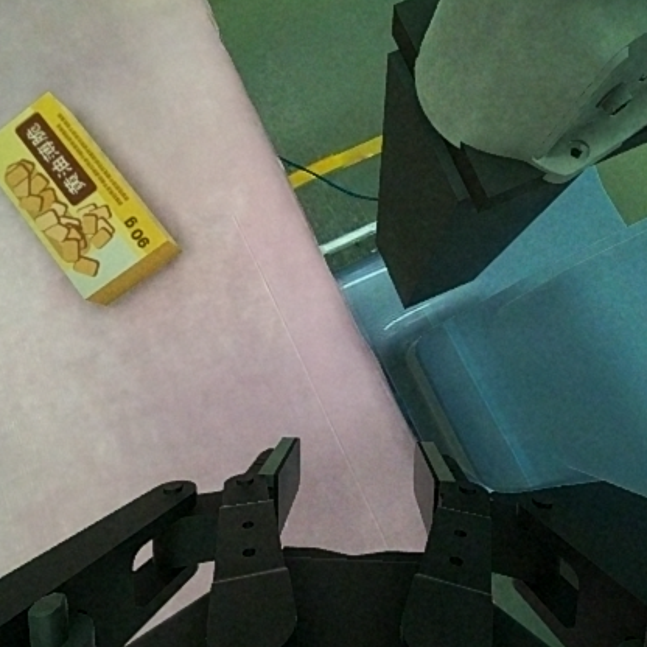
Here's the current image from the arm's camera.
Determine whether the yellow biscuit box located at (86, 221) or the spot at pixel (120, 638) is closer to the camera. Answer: Pretty sure it's the spot at pixel (120, 638).
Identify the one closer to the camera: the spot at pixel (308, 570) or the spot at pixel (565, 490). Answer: The spot at pixel (308, 570) is nearer the lens.
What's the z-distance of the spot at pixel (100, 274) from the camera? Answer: It's roughly 10.9 inches from the lens.
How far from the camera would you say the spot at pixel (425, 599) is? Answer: It's 1.9 inches away.
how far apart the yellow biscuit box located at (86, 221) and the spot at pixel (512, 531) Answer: It's about 12.8 inches.
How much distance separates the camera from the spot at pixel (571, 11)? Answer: I'd estimate 6.9 inches.
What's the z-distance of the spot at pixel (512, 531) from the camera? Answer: I'd estimate 3.4 inches.
